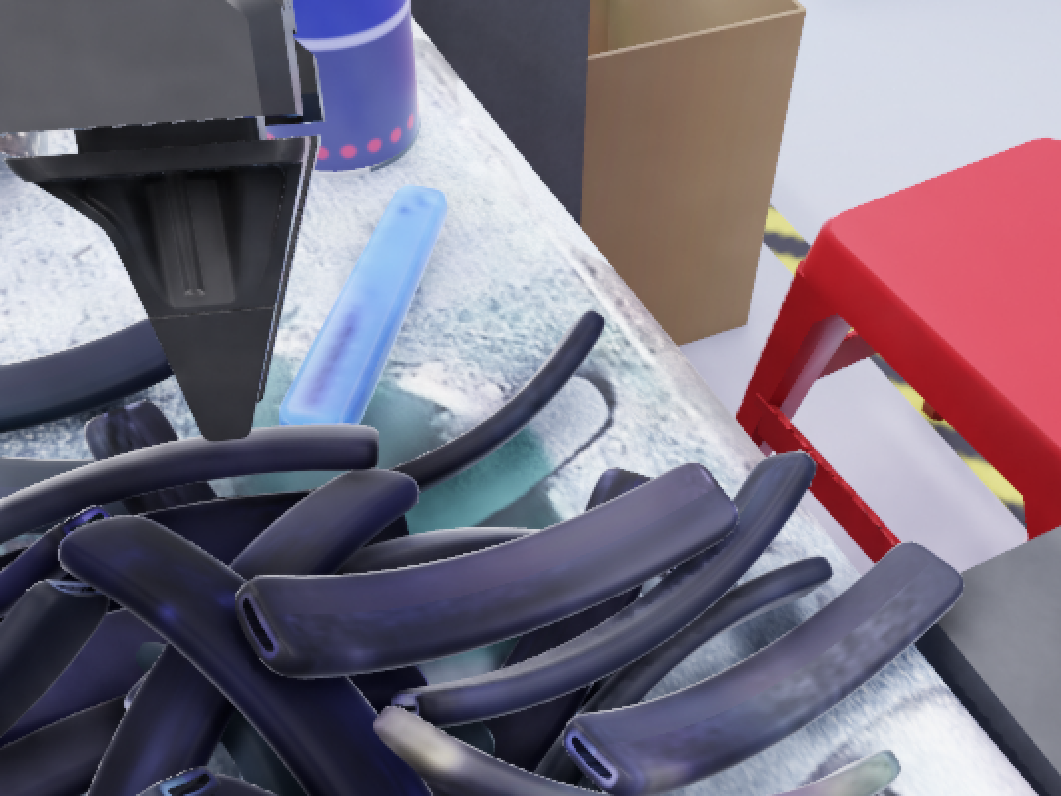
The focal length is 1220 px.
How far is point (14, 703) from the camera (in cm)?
26.6
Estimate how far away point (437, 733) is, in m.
0.268
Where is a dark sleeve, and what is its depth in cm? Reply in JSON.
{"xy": [348, 441], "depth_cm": 31.9}
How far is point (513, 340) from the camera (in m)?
0.427
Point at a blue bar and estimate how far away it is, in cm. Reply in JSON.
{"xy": [399, 260], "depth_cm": 43.0}
